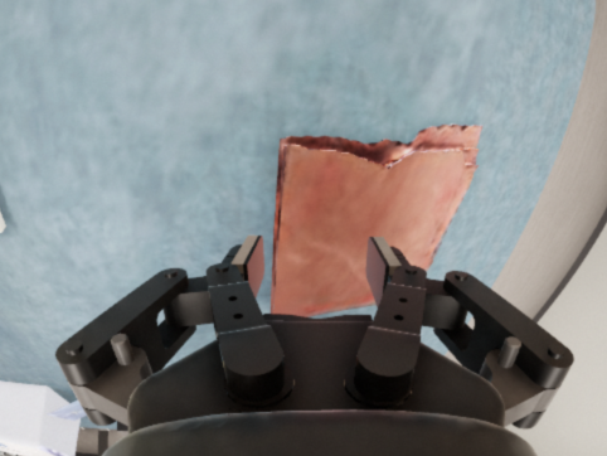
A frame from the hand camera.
Looking through the camera, pixel x=304, y=142 is about 184 mm away.
Pixel x=297, y=431 and pixel x=304, y=142 are 175 mm apart.
Pixel x=297, y=431 appears at a camera distance of 23 mm.
Given pixel x=392, y=227 and pixel x=315, y=310, the farther one from the lens is pixel x=315, y=310.
In this image, the depth of pixel x=363, y=398 is roughly 55 mm.
For pixel x=325, y=343 versus pixel x=13, y=418, closer to the camera is pixel x=325, y=343.
